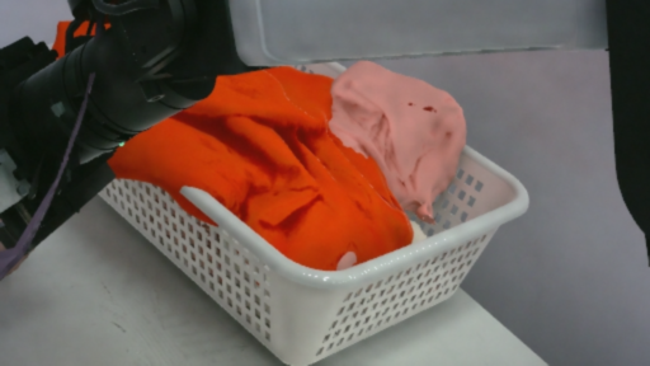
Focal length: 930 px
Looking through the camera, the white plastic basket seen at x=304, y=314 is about 61 cm away.
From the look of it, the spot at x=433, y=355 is 71 cm from the camera.
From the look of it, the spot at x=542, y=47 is 33 cm from the camera.
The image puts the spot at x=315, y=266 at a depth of 64 cm.
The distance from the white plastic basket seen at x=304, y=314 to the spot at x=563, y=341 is 29 cm.
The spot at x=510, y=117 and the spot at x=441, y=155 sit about 8 cm from each other.
